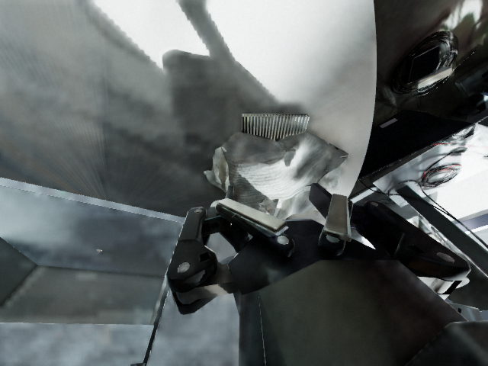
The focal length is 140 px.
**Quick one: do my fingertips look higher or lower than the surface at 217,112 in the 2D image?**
In the 2D image, the fingertips appear lower than the surface at 217,112.

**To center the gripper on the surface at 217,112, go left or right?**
Left, I think.

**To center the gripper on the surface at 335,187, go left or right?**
Right, I think.

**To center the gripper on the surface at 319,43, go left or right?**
Right, I think.

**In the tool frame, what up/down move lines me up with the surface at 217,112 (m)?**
Go 0.083 meters up.

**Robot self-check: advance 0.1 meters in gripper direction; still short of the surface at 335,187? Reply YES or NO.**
NO.

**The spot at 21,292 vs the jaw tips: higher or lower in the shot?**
The spot at 21,292 is lower in the shot.

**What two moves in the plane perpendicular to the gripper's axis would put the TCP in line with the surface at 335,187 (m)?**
It's 0.141 meters right and 0.042 meters down.

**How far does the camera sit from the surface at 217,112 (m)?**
It's about 0.174 meters away.

